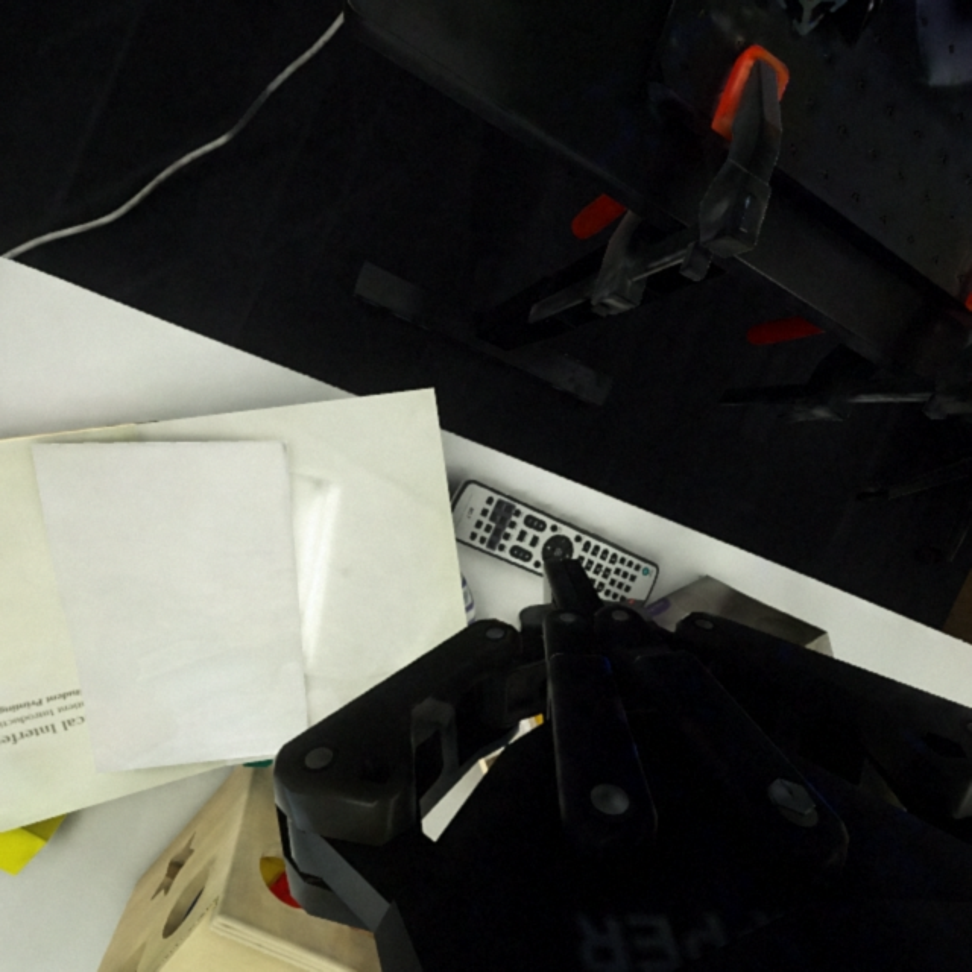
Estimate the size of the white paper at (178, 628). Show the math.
Real size ≈ 21.5 cm
Endpoints: (158, 442), (193, 762)
Apparent size = sqrt((193 - 158)^2 + (762 - 442)^2) = 322 px
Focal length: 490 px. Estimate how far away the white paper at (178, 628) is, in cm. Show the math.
Distance = focal length * real size / apparent size = 490 * 21.5 / 322 = 32.7 cm
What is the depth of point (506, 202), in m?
1.114
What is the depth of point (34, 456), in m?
0.283
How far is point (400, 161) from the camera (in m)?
1.039
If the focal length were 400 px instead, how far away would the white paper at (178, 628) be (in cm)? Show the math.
Distance = focal length * real size / apparent size = 400 * 21.5 / 322 = 26.7 cm
